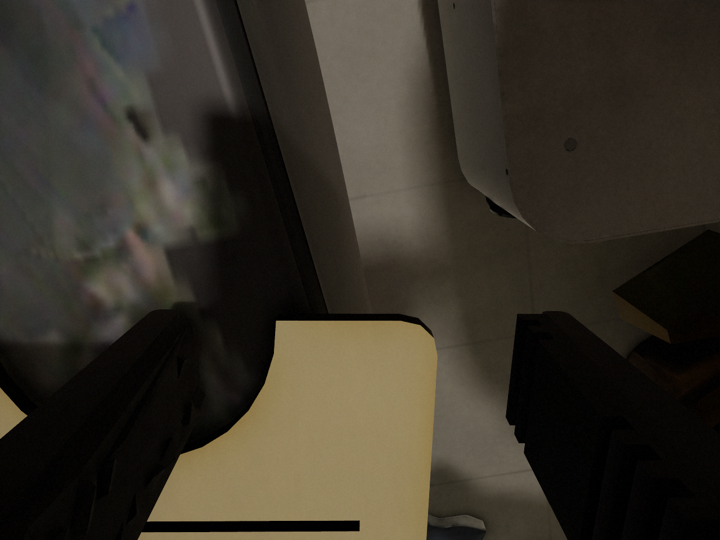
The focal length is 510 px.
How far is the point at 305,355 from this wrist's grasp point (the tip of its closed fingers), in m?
0.01

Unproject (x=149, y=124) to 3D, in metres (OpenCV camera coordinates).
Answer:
(-0.030, -0.021, 0.072)

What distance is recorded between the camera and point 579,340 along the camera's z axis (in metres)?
0.06

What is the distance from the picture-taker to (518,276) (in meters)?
0.89

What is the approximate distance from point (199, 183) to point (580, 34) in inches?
19.81

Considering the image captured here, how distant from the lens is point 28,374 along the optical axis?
0.08 metres

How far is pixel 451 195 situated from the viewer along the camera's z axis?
2.762ft

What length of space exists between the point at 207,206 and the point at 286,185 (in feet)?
0.04

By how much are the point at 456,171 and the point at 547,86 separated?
0.34 metres

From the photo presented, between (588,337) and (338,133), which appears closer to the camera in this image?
(588,337)

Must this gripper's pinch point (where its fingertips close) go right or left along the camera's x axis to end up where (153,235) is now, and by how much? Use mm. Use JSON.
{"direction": "left", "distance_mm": 31}

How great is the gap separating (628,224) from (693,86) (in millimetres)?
142

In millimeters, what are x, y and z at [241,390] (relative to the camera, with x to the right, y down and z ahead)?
(-20, 20, 85)

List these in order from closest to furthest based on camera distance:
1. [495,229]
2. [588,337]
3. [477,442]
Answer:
[588,337] → [495,229] → [477,442]

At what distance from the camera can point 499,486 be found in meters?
1.03

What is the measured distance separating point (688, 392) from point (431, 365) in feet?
2.66

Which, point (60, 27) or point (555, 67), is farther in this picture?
point (555, 67)

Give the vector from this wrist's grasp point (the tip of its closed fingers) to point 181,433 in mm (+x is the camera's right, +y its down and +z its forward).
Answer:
(-22, 7, -7)

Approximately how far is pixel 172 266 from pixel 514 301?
2.885 ft

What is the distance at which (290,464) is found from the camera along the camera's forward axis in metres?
0.09

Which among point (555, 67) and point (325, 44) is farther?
point (325, 44)

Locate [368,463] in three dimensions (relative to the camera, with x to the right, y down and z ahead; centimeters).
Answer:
(0.1, 3.3, 8.6)

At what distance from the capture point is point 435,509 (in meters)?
1.04

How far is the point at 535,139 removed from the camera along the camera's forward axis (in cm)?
50.1

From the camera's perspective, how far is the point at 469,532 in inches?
40.48

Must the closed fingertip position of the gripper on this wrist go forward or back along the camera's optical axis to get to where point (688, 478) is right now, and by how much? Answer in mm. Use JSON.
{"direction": "back", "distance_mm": 33}

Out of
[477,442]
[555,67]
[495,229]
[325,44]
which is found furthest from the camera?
[477,442]
